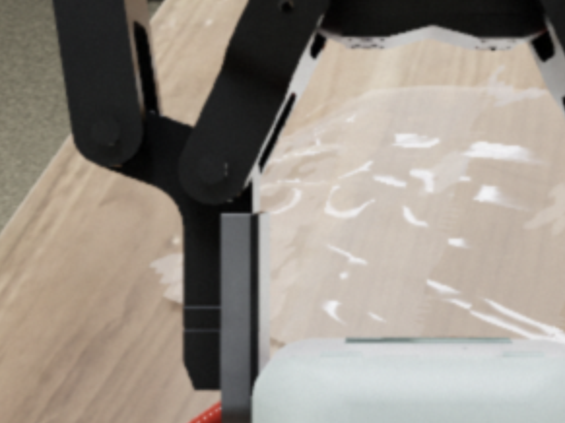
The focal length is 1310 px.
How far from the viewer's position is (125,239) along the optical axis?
45.4 centimetres

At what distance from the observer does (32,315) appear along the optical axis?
0.424 m

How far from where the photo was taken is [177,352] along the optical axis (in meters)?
0.406

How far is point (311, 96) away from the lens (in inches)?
20.70

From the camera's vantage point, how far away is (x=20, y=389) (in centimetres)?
39.7

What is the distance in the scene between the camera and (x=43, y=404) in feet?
1.282

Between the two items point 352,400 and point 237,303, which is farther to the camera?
point 237,303

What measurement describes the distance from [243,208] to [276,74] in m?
0.025

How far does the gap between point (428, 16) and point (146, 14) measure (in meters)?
0.055

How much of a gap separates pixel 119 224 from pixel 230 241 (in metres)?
0.241

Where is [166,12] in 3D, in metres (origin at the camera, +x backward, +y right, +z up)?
(-0.588, -0.051, 0.088)

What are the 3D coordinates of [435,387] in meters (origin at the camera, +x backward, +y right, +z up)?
(-0.203, 0.024, -0.027)

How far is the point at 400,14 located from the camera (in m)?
0.223

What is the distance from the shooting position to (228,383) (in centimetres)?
22.6

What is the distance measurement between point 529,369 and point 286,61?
0.064 meters

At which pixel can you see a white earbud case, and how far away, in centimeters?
(459, 414), 20.2 centimeters
